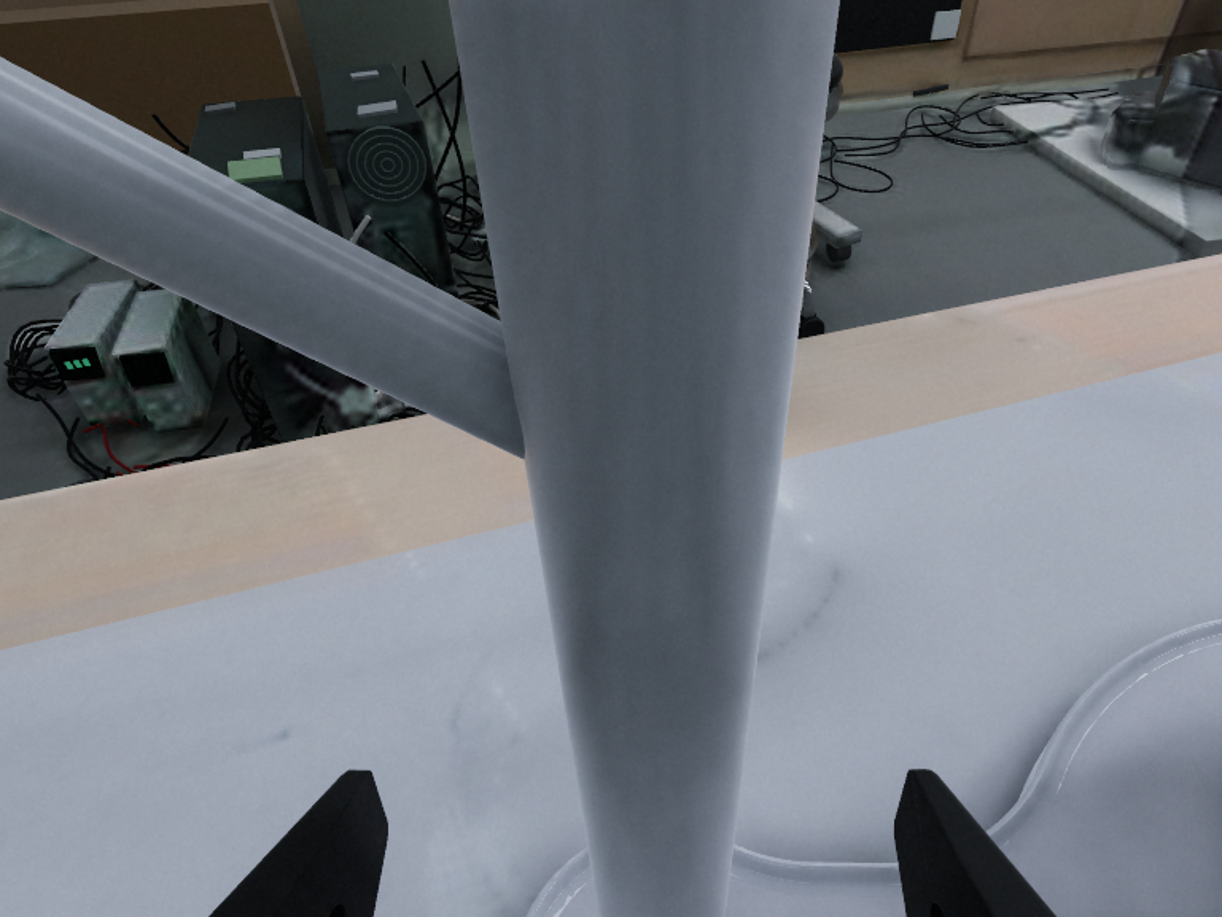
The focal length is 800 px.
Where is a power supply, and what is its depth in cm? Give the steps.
Pixel: (180, 366)
Endpoints: (135, 295), (200, 426)
Span in pixels = √((200 - 135)² + (426 - 295)²) = 146 px
Real span ≈ 26.8 cm
Depth = focal length × real span / span in pixels = 800 × 26.8 / 146 = 146.8 cm
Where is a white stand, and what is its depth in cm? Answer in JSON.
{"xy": [649, 358], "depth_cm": 4.4}
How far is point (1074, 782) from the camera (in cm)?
16.6
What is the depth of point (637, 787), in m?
0.077
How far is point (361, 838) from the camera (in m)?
0.101
